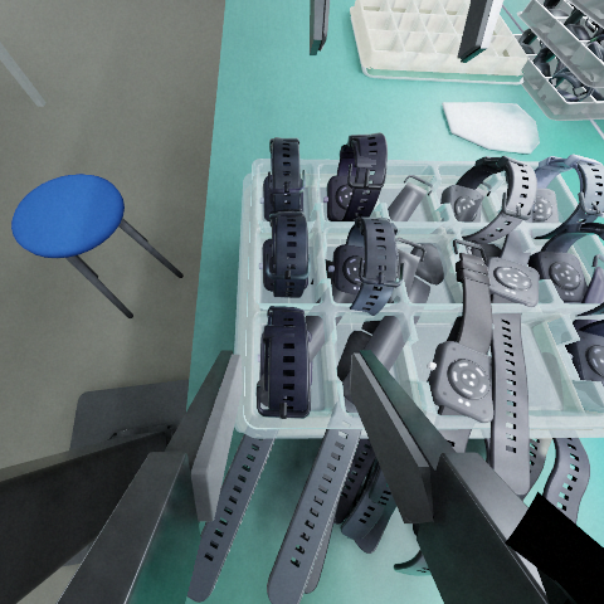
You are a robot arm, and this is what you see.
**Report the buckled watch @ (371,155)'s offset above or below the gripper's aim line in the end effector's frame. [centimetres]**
In the gripper's frame, the vertical correction needed to align with the buckled watch @ (371,155) is 9.5 cm up.

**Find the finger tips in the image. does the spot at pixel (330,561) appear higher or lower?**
In the image, the spot at pixel (330,561) appears lower than the finger tips.

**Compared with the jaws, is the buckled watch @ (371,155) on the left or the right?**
For alignment with the buckled watch @ (371,155), the direction of travel is right.

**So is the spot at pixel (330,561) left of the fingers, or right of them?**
Relative to the end effector, the spot at pixel (330,561) falls on the right.

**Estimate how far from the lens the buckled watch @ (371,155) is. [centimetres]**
The camera is separated from the buckled watch @ (371,155) by 16.9 cm.

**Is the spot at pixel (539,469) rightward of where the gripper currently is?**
yes

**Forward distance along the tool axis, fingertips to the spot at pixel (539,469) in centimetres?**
The forward offset of the spot at pixel (539,469) from the gripper's fingertips along the gripper's axis is 5.9 cm.

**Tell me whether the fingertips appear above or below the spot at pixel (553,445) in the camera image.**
In the camera image, the fingertips are above the spot at pixel (553,445).

